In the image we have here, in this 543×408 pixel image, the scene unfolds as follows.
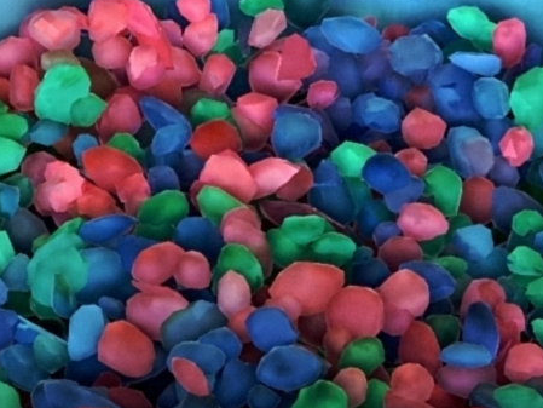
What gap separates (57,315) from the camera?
336 mm

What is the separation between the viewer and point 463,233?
339 mm

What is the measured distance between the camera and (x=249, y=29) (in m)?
0.358

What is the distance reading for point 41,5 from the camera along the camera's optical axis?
0.359 metres

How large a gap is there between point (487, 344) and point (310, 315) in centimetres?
2.2

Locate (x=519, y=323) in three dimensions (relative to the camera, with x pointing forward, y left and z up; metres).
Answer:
(0.327, -0.030, -0.014)

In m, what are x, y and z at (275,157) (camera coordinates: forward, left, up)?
(0.340, 0.000, 0.006)

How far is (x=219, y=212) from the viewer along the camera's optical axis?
13.20 inches

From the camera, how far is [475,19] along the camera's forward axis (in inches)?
14.02

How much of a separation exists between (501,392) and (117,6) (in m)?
0.075

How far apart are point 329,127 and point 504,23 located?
0.028 m

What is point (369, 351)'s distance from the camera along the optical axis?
32.1 cm

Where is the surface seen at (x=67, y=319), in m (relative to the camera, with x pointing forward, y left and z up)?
(0.343, 0.026, -0.014)

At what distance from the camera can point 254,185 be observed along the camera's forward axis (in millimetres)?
339

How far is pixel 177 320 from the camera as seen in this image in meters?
0.323
